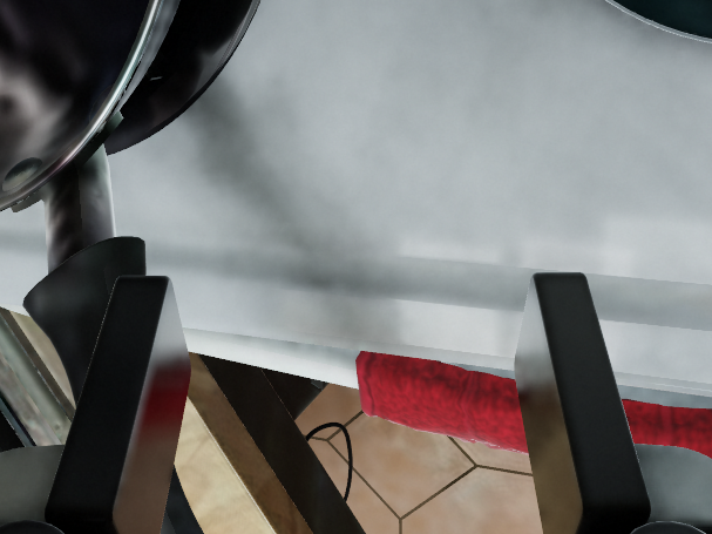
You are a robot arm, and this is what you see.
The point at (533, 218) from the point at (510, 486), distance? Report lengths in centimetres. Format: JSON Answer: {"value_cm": 114.7}
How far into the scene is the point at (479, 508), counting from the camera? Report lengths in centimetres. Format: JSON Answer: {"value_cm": 132.2}
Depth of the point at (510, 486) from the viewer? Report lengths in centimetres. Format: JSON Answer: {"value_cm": 128.8}
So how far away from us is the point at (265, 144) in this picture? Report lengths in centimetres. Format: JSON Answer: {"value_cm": 23.6}
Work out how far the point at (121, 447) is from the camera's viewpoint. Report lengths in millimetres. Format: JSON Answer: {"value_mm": 92}
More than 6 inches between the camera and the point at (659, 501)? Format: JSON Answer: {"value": false}
